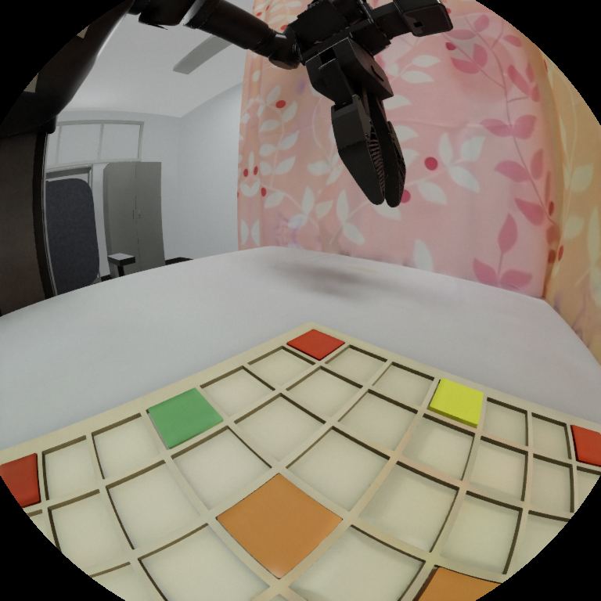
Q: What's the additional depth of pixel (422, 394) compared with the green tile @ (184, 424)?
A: 23 millimetres
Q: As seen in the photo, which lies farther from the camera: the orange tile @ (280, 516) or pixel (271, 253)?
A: Pixel (271, 253)
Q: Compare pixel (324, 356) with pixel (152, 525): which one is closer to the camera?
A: Pixel (152, 525)
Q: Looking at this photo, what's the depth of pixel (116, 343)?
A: 135 millimetres
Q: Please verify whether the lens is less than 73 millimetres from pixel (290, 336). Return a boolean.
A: False
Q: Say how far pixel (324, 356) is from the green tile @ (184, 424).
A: 80 millimetres
